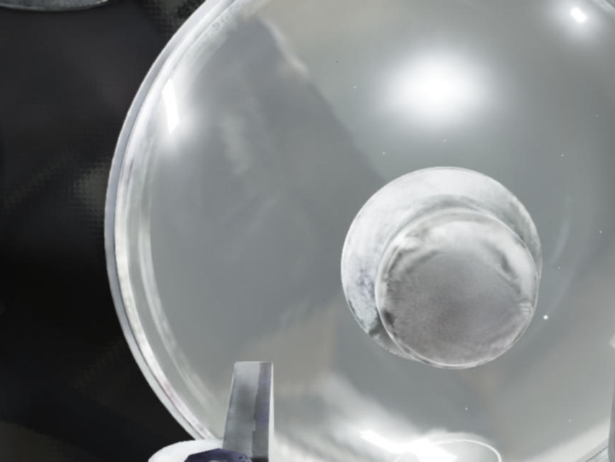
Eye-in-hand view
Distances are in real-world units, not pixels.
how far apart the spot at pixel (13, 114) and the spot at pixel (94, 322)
9.1 centimetres
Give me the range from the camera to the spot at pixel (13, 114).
32.4 centimetres
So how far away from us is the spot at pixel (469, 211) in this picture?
20.8 centimetres
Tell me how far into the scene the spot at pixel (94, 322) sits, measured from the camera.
34.6 centimetres
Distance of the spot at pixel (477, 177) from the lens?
22.6 centimetres
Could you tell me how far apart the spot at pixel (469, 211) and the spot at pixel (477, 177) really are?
2.2 centimetres
